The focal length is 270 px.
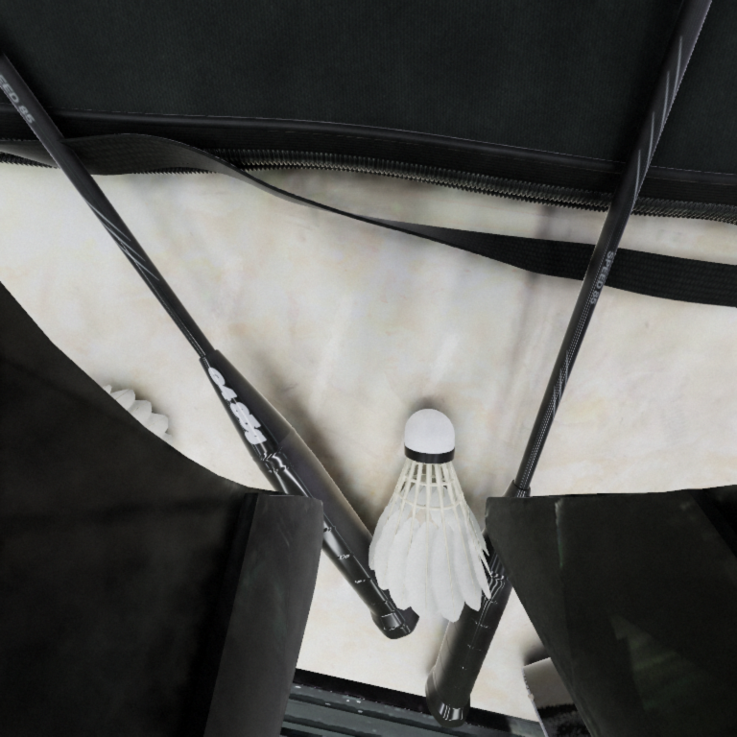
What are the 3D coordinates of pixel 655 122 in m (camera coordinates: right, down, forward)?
(0.095, -0.081, 0.088)

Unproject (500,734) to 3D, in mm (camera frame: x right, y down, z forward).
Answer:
(116, 321, 233)

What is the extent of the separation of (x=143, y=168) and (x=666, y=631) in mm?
195

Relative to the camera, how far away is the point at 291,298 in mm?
140

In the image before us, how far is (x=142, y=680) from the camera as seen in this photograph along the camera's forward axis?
0.071 ft

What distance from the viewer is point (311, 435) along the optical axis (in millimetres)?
160

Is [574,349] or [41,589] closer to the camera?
[41,589]

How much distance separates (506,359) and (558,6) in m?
0.131

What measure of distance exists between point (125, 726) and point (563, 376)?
0.144 m

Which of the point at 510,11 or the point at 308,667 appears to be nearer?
the point at 510,11

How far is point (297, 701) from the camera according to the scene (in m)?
0.217

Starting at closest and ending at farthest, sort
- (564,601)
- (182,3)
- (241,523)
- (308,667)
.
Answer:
1. (241,523)
2. (564,601)
3. (182,3)
4. (308,667)

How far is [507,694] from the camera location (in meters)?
0.221

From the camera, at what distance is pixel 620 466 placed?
6.49 inches

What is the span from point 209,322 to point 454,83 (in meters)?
0.147

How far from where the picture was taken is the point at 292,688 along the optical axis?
0.717 feet

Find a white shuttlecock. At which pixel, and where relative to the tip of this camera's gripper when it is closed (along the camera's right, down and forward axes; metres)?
(409, 551), offset (0.006, 0.044, 0.037)

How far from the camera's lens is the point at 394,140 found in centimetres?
9.8

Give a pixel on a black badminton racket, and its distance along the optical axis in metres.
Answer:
(343, 524), 0.143 metres
